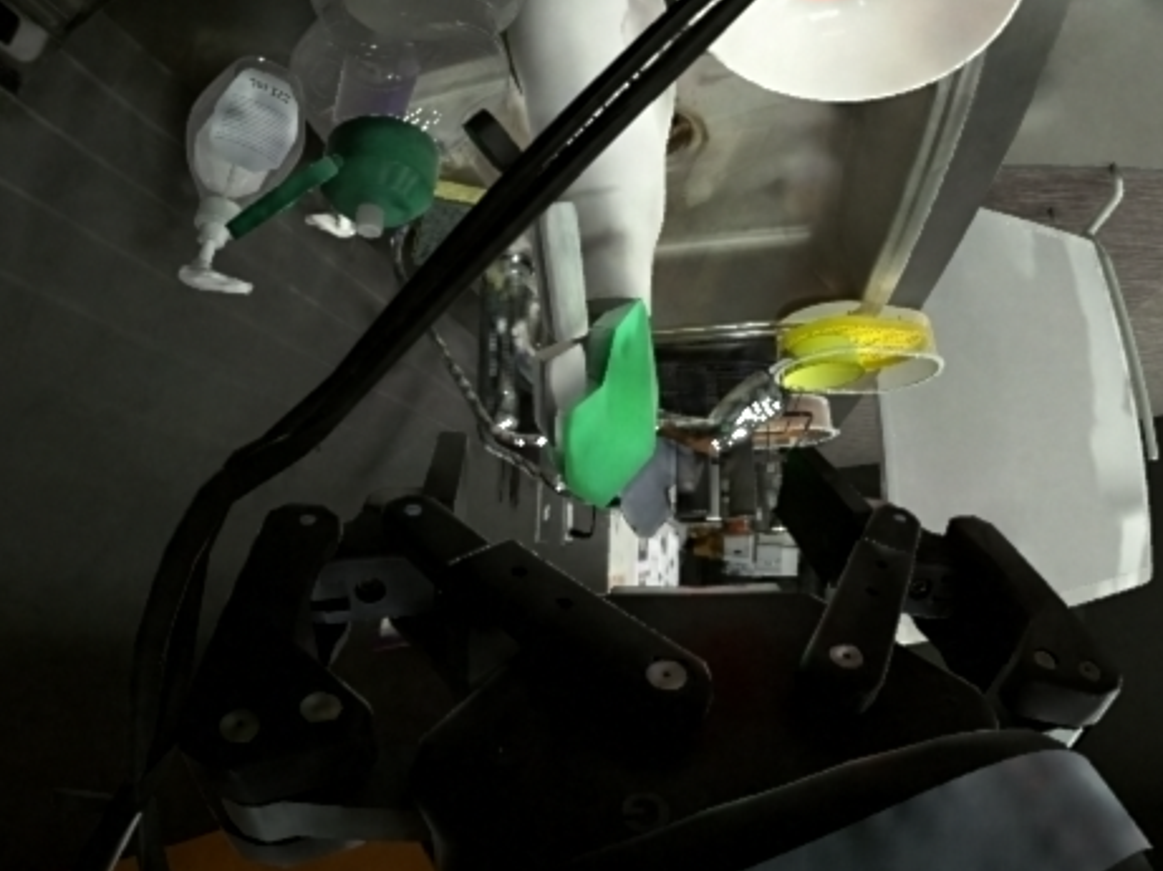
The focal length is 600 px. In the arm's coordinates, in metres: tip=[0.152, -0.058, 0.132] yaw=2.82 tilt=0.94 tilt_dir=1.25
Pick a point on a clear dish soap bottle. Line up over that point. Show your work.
Clear dish soap bottle: at (397, 31)
Spot straight below the gripper: (624, 317)
Gap right in the image ~ -0.066 m
Gap up in the image ~ 0.059 m
Image right, in the arm's axes = (cos(yaw), sin(yaw)) = (cos(2.82), sin(2.82)) = (-0.949, 0.316)
Image up, in the arm's axes = (-sin(yaw), cos(yaw)) = (-0.316, -0.949)
Move = gap right * image right + gap up * image up = -0.066 * (-0.949, 0.316) + 0.059 * (-0.316, -0.949) = (0.044, -0.077) m
Goal = tip + move = (0.152, -0.058) + (0.044, -0.077) = (0.196, -0.135) m
Length of the move = sqrt(0.044**2 + (-0.077)**2) = 0.089 m
Lined up before the move (within 0.02 m)? 0.089 >= 0.02, so no
